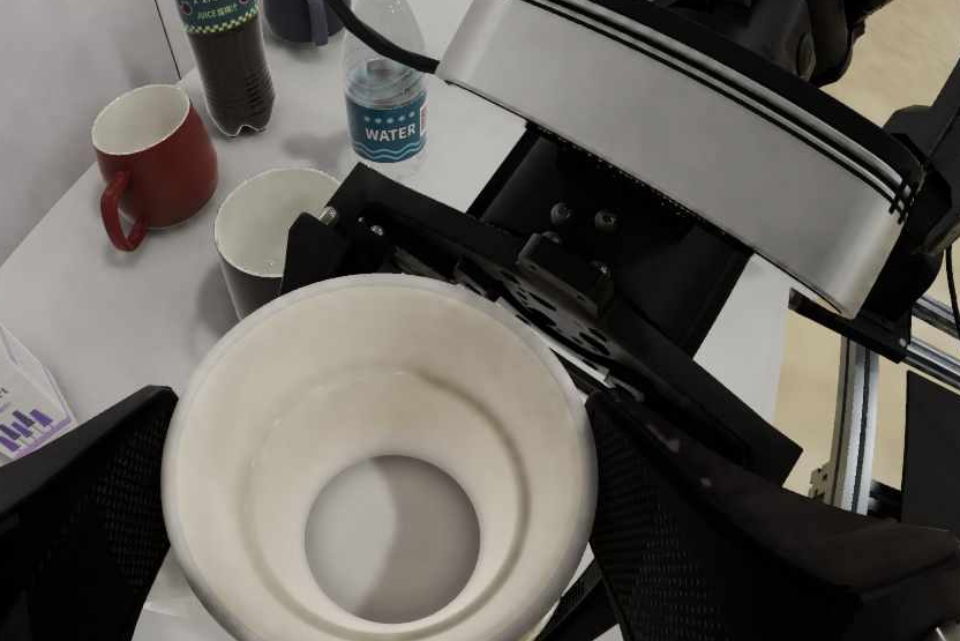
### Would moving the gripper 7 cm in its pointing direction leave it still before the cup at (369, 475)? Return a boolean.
false

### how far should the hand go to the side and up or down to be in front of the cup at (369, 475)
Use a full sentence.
The lateral and vertical move bringing the gripper in line with the cup at (369, 475) is 0.6 cm to the left and 4.4 cm down.

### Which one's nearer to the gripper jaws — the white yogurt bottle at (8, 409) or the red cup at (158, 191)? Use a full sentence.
Weighing the white yogurt bottle at (8, 409) against the red cup at (158, 191), the one closer to the hand is the white yogurt bottle.

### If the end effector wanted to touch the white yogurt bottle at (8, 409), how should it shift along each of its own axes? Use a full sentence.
The gripper should go 23.2 cm to the left, 10.5 cm down and 16.5 cm forward.

